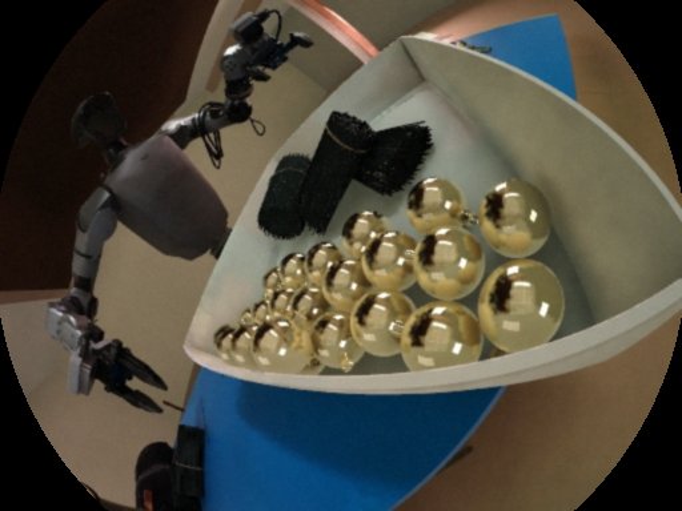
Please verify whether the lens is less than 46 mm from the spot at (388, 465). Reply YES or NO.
NO

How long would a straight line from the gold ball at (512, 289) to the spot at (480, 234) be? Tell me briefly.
~55 mm

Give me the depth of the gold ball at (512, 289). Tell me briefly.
The gold ball at (512, 289) sits about 54 mm away.

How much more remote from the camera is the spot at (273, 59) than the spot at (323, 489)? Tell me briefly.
Depth difference is 215 mm.

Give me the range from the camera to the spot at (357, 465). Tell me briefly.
Its depth is about 90 mm.

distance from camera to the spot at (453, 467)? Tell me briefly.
The spot at (453, 467) sits about 497 mm away.

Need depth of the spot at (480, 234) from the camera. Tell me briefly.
Approximately 102 mm.

